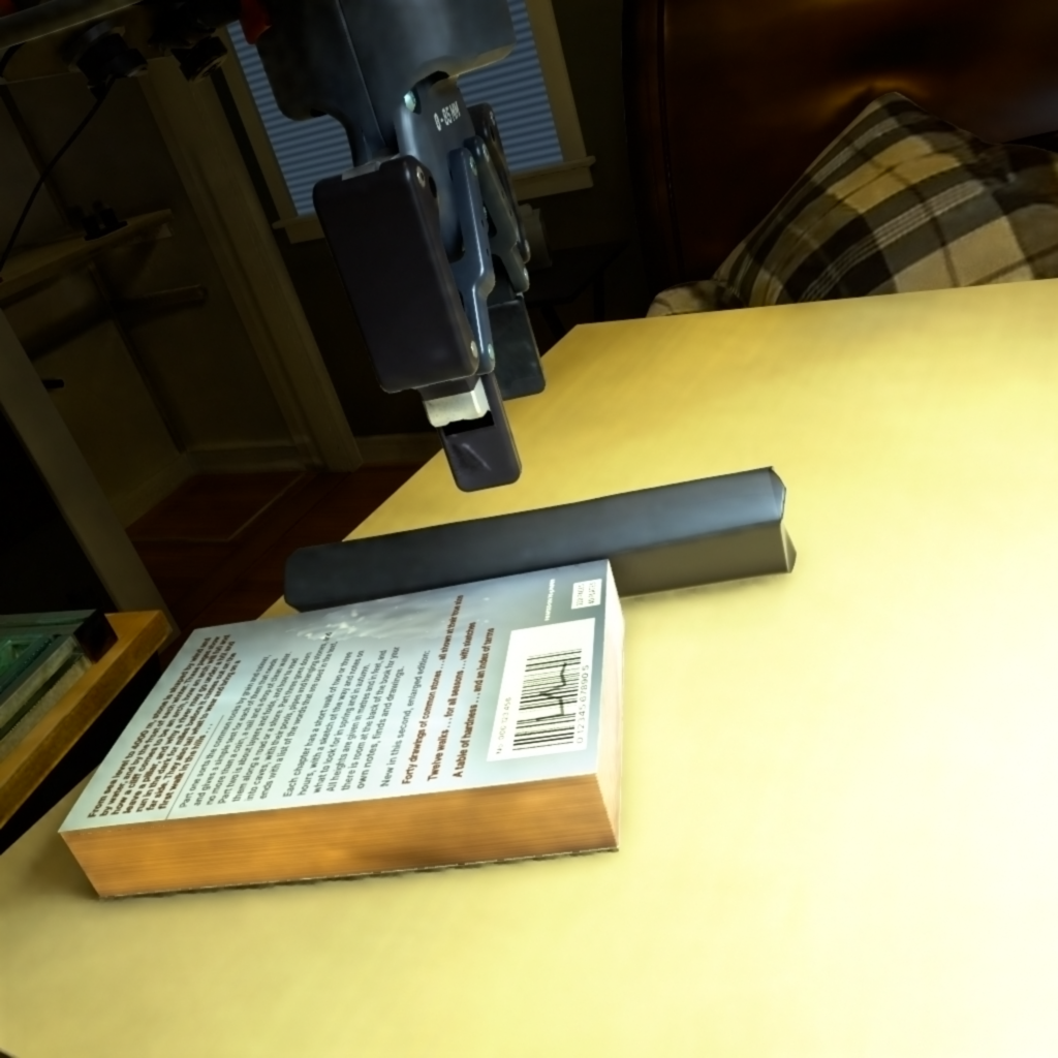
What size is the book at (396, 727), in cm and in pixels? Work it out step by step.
Physical size ~ 17.4 cm
Edge pixels: (103, 760), (622, 702)
Size in the image = sqrt((622 - 103)**2 + (760 - 702)**2) = 522 px
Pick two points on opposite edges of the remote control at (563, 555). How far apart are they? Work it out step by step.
Physical size ~ 18.8 cm
Edge pixels: (285, 602), (783, 519)
Size in the image = sqrt((783 - 285)**2 + (602 - 519)**2) = 505 px
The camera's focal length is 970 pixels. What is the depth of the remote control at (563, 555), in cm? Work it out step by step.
Distance = focal length * physical size / size in the image = 970 * 18.8 / 505 = 36.1 cm
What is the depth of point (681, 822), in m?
0.276
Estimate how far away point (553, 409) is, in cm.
57.2
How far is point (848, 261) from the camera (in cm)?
154.4
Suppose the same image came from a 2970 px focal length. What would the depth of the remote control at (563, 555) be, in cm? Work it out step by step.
Distance = focal length * physical size / size in the image = 2970 * 18.8 / 505 = 110.6 cm
